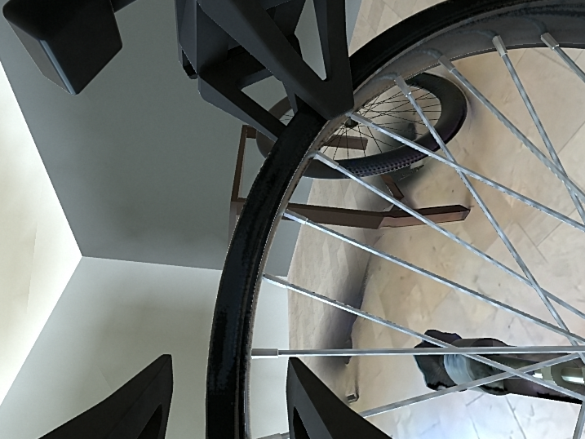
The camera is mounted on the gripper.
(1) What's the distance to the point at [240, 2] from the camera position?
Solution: 13.8 cm
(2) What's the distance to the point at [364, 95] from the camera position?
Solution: 18.1 cm
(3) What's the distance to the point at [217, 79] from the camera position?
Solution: 19.3 cm
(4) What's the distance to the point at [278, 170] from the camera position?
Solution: 14.4 cm
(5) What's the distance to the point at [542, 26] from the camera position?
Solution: 22.2 cm
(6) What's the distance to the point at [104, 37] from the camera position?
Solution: 15.9 cm
